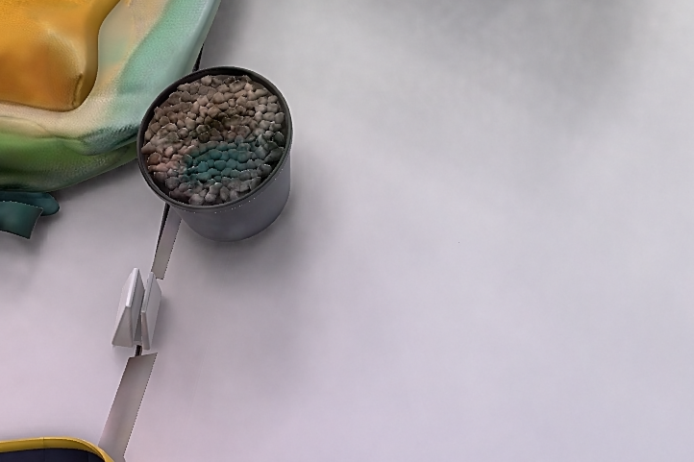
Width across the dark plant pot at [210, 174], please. 0.10m
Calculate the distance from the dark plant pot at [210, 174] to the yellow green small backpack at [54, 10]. 0.20m
